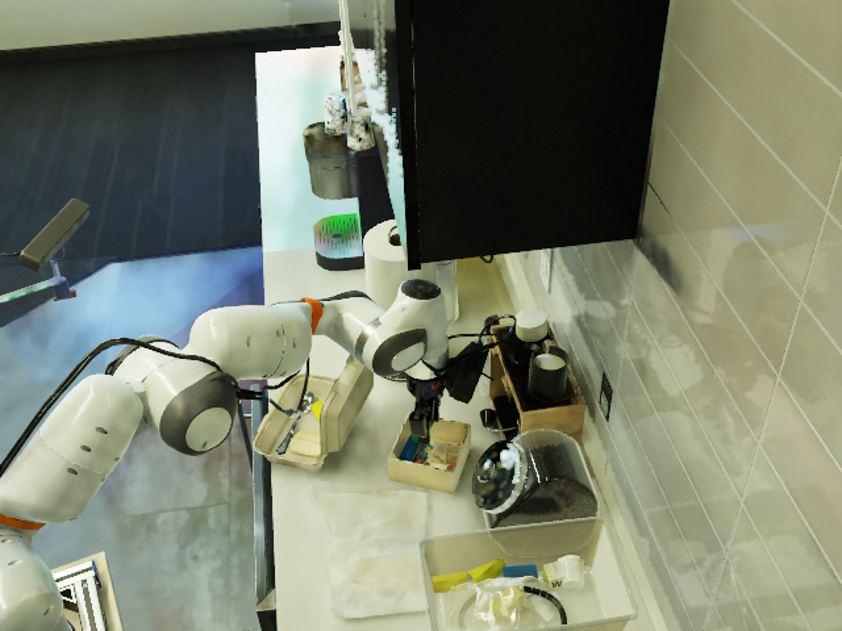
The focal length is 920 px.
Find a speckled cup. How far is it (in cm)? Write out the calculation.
Pixel: (332, 124)
Edges: (336, 93), (336, 135)
Apparent size = 135 - 93 = 42 px
Actual size: about 9.7 cm
Distance from the camera = focal length * actual size / apparent size = 920 * 9.7 / 42 = 212.5 cm
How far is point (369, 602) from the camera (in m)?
1.59
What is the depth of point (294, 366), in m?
1.37
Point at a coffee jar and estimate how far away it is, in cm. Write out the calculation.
Pixel: (550, 490)
Edges: (532, 430), (543, 523)
Apparent size = sqrt((543 - 532)^2 + (523 - 430)^2) = 94 px
Actual size: about 16.0 cm
Distance from the camera = focal length * actual size / apparent size = 920 * 16.0 / 94 = 156.6 cm
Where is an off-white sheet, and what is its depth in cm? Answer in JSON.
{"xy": [362, 540], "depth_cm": 168.7}
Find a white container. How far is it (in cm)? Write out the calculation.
Pixel: (574, 571)
Edges: (569, 554), (577, 589)
Apparent size = sqrt((577 - 569)^2 + (589 - 554)^2) = 36 px
Actual size: about 5.9 cm
Distance from the camera = focal length * actual size / apparent size = 920 * 5.9 / 36 = 150.8 cm
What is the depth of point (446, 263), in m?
2.06
